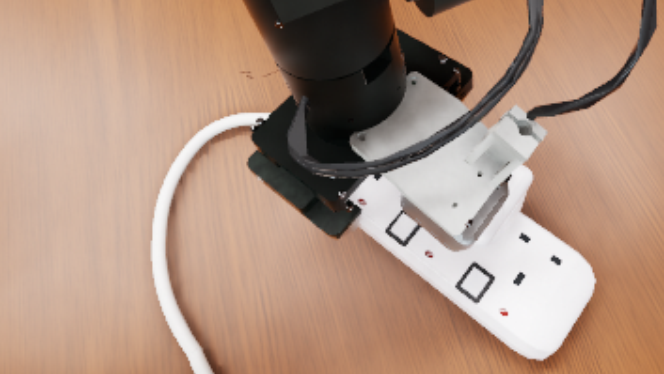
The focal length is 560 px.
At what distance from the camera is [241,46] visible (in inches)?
18.22

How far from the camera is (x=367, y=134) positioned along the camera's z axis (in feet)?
0.89

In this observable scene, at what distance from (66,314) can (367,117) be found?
271 mm

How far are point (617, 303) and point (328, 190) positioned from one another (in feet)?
0.67

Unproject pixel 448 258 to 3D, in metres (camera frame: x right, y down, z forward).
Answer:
(0.072, 0.042, 0.335)

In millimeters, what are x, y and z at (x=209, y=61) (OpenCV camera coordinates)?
(-94, -104, 465)

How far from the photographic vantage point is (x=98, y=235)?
435mm

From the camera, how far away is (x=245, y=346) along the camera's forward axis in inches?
15.15

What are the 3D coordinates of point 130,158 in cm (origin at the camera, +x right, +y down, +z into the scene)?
(-14.5, -2.5, 45.0)

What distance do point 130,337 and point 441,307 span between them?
202 millimetres

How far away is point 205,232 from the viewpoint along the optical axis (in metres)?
0.42

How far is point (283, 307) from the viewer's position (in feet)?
1.27

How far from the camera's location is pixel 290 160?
28.9cm

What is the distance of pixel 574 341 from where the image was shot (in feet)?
1.10

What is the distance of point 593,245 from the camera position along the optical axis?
35.0 centimetres

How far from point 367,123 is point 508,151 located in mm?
68

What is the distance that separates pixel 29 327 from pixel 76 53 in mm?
215
